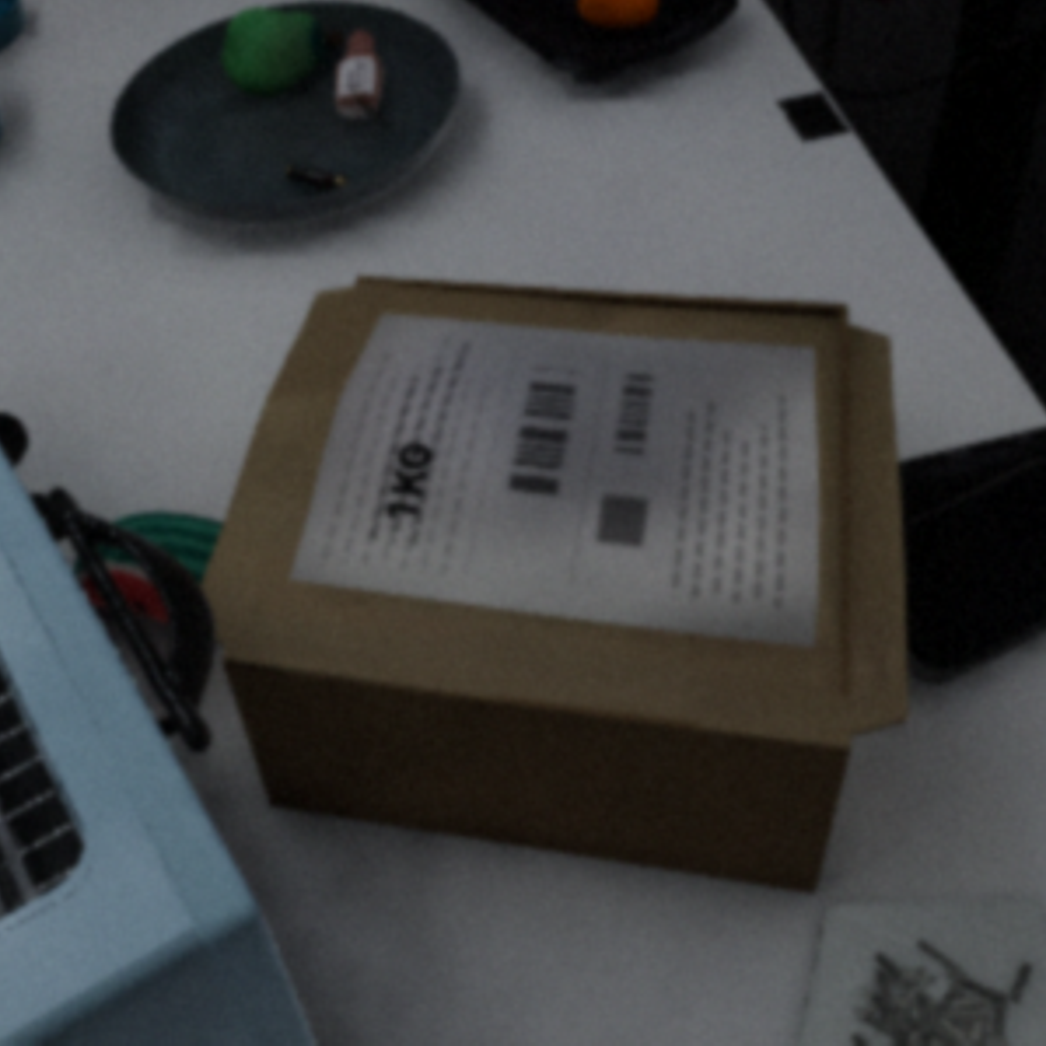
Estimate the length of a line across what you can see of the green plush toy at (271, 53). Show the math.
Real size: about 7.8 cm
Edges: (224, 46), (325, 62)
Apparent size = sqrt((325 - 224)^2 + (62 - 46)^2) = 102 px
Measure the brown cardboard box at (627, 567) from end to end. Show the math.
Real size: about 27.6 cm
Edges: (231, 504), (905, 612)
Apparent size = sqrt((905 - 231)^2 + (612 - 504)^2) = 683 px
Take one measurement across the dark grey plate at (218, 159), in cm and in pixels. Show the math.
Real size: about 24.9 cm
Edges: (119, 159), (458, 69)
Apparent size = sqrt((458 - 119)^2 + (159 - 69)^2) = 351 px
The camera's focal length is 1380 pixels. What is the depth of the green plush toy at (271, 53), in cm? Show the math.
Depth = focal length * real size / apparent size = 1380 * 7.8 / 102 = 105.5 cm
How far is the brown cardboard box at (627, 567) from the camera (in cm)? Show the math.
Depth = focal length * real size / apparent size = 1380 * 27.6 / 683 = 55.8 cm
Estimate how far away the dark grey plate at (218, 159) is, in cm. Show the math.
Depth = focal length * real size / apparent size = 1380 * 24.9 / 351 = 97.9 cm
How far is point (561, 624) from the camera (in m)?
0.549
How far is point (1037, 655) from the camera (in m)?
0.630
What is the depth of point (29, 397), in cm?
85.5
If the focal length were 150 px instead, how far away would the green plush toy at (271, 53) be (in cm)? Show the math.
Depth = focal length * real size / apparent size = 150 * 7.8 / 102 = 11.5 cm
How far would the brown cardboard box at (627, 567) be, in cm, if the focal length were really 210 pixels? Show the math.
Depth = focal length * real size / apparent size = 210 * 27.6 / 683 = 8.5 cm
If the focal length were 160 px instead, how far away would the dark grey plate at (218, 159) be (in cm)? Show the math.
Depth = focal length * real size / apparent size = 160 * 24.9 / 351 = 11.4 cm
